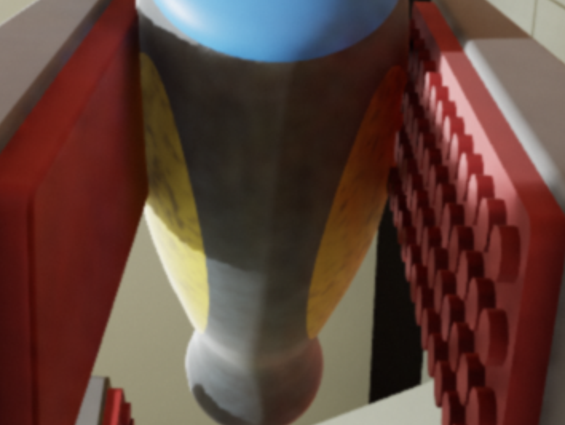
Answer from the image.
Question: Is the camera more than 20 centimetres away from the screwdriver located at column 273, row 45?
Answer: No

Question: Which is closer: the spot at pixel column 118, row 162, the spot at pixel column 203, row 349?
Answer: The spot at pixel column 118, row 162

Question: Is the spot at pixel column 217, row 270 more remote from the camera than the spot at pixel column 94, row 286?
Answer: Yes

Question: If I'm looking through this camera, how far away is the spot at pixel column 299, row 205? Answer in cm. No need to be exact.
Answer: 10 centimetres

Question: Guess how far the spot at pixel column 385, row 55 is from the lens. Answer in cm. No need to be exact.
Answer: 9 centimetres

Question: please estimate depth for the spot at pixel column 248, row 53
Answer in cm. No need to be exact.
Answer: 8 centimetres

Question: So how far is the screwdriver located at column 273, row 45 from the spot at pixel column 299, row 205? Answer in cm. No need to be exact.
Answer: 2 centimetres

